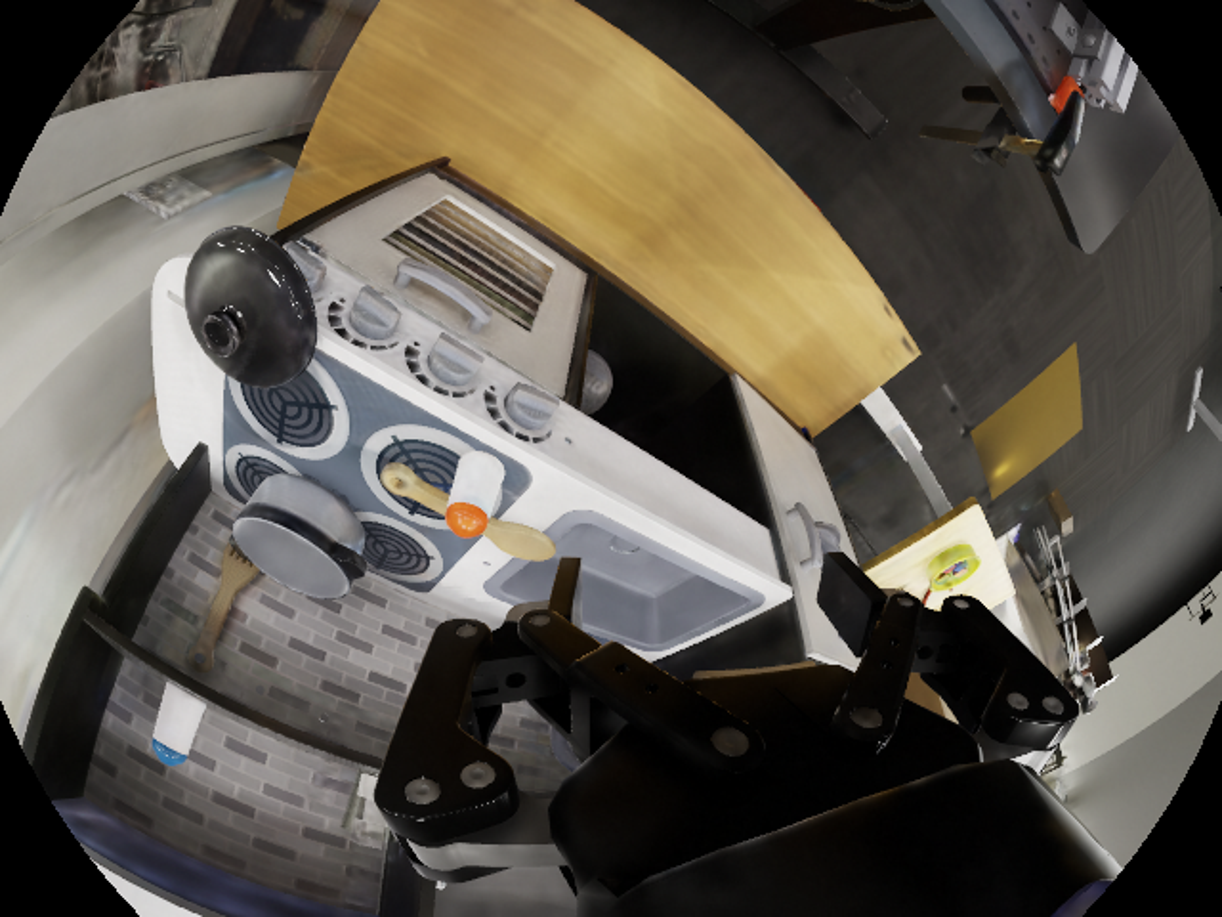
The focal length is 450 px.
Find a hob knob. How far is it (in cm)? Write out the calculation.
Pixel: (524, 411)
Edge pixels: (506, 395), (551, 418)
Size in pixels = √((551 − 506)² + (418 − 395)²) = 51 px
Actual size ≈ 4.0 cm
Depth = focal length × actual size ÷ size in pixels = 450 × 4.0 ÷ 51 = 35.3 cm
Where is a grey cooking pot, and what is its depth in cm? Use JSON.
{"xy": [306, 556], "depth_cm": 38.8}
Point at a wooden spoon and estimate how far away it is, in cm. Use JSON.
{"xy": [531, 545], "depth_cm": 36.7}
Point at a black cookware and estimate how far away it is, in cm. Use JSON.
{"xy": [268, 304], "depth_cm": 20.1}
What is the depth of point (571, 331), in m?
0.50
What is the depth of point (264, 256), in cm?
18.5
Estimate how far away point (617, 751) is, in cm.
6.7
